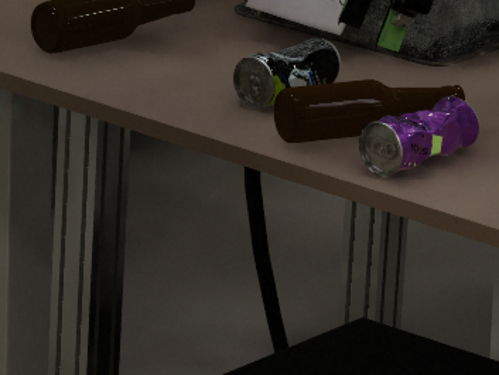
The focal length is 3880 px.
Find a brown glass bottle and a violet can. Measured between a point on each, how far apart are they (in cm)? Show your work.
Brown glass bottle: pixel (94, 9), depth ≈ 397.1 cm
Violet can: pixel (396, 135), depth ≈ 363.1 cm
Offset in the image plane ≈ 34.0 cm
Depth offset = 397.1 − 363.1 = 34.0 cm
Total distance = √(offset in the image plane² + depth offset²) = √(34.0² + 34.0²) = 48.1 cm
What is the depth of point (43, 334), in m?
4.419
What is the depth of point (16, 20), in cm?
407.2
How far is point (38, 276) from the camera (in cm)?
439.1
